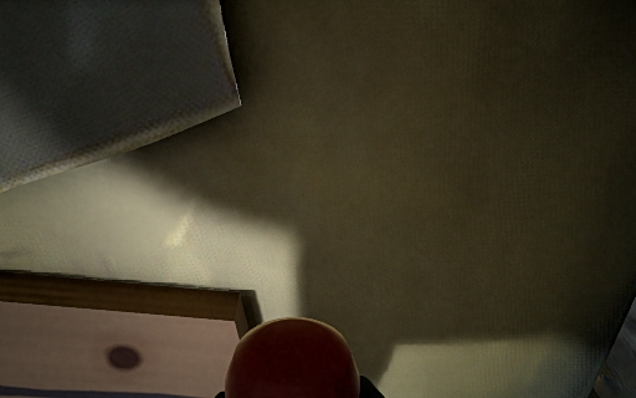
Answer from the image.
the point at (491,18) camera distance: 0.12m
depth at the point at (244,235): 0.14m
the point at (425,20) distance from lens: 0.12m
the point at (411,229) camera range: 0.14m
